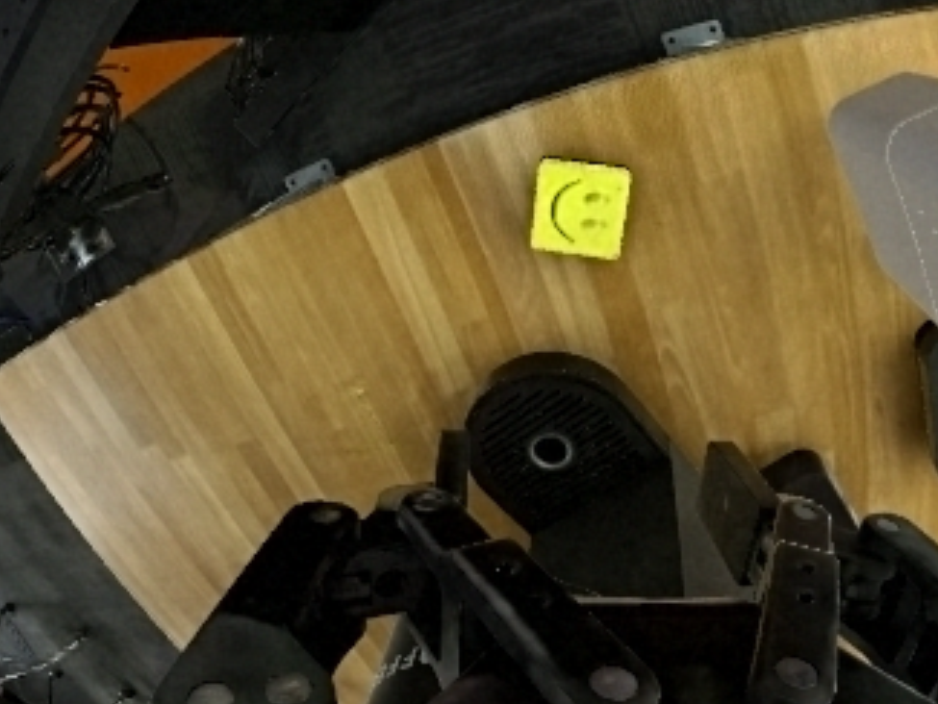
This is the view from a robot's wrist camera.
1. will need to grip the yellow smiley face block at [575, 200], how wide is it
Roughly is fine.
5 cm
2. Estimate the real-world distance between the slotted drip tray at [647, 451] and the yellow smiley face block at [575, 200]. Roughly is fine.
Close to 17 cm.
3. Which is nearer to the camera, would you say: the slotted drip tray at [647, 451] or the yellow smiley face block at [575, 200]?
That's the yellow smiley face block.
